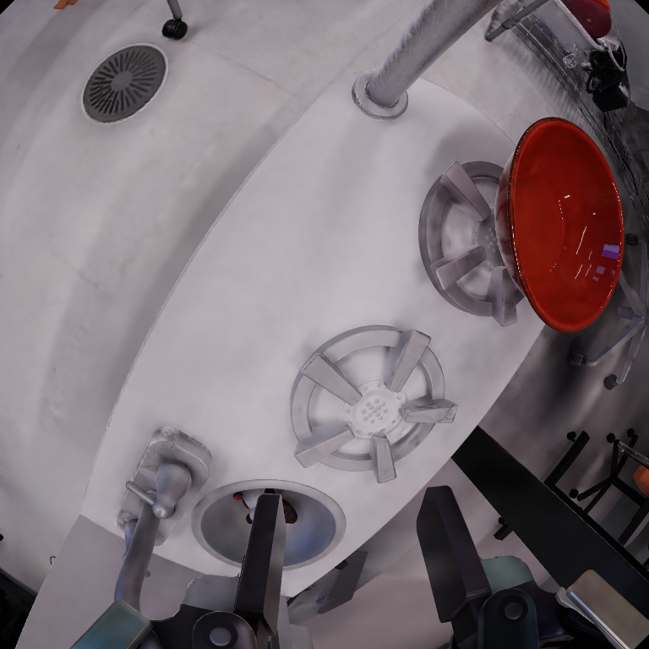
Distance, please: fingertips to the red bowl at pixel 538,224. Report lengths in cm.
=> approx. 26 cm
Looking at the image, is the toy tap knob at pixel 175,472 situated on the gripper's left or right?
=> left
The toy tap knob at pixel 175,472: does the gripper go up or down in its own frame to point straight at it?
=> down
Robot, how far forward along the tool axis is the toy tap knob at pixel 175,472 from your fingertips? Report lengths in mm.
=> approx. 94 mm
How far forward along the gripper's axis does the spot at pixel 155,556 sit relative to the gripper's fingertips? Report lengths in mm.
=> approx. 97 mm
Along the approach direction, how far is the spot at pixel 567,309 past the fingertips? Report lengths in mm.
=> approx. 129 mm
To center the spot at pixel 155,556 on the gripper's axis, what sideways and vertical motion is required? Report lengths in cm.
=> left: 21 cm, then down: 26 cm
